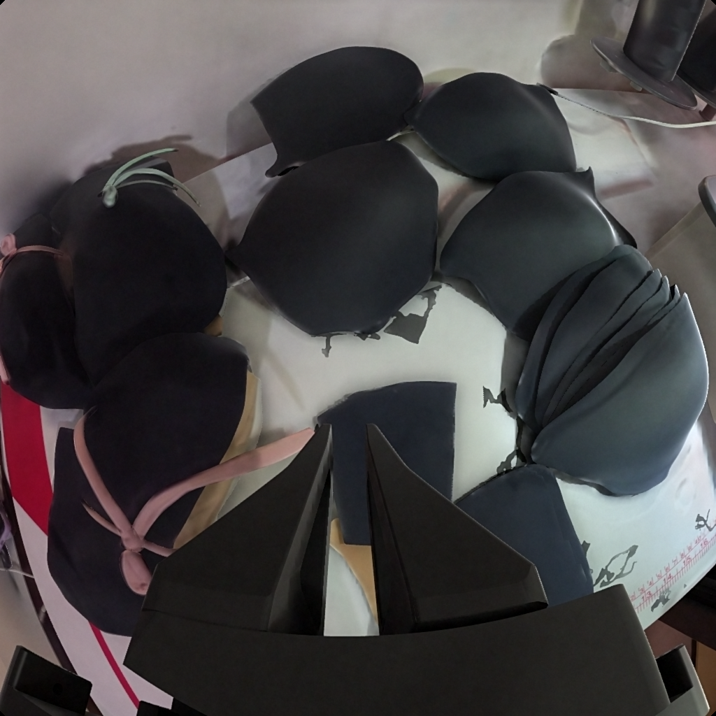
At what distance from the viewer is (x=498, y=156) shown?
0.755 feet

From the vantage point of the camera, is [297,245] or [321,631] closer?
[321,631]

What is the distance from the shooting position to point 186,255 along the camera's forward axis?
199mm

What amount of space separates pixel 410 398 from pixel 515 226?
0.432ft

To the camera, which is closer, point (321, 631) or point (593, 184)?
point (321, 631)

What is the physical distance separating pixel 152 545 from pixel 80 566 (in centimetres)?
6.8

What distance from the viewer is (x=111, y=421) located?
0.511 feet

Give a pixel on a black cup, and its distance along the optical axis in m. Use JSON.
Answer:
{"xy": [531, 266], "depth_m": 0.200}

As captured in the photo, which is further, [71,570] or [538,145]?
[538,145]

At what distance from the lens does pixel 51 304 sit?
17.7 cm

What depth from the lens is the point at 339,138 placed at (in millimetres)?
244

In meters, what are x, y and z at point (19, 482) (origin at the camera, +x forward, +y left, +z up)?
(0.217, 0.348, -0.128)

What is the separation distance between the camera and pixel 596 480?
0.579 ft

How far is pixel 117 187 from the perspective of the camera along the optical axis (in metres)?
0.175

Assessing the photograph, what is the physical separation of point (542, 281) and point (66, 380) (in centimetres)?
34.5

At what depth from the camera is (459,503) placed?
0.622 feet

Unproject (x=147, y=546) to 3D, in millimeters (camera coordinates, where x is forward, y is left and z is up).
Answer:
(125, 99, -88)

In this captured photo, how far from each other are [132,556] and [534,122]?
1.260ft

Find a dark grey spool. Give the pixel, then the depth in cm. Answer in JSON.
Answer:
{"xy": [626, 70], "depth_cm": 16.8}
